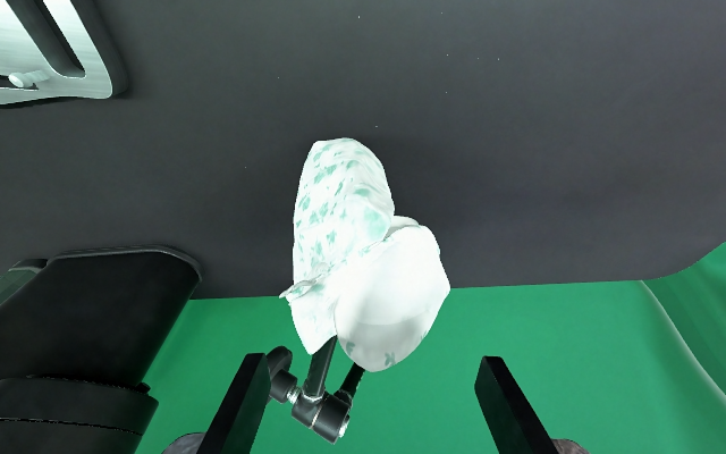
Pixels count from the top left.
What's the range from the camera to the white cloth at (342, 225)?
16.2 cm
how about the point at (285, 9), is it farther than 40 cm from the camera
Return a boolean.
false
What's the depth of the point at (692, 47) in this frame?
22.2 cm
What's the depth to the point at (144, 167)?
30.6 cm
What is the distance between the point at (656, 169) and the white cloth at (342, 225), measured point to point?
42.0 cm
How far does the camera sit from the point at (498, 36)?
21.7 cm
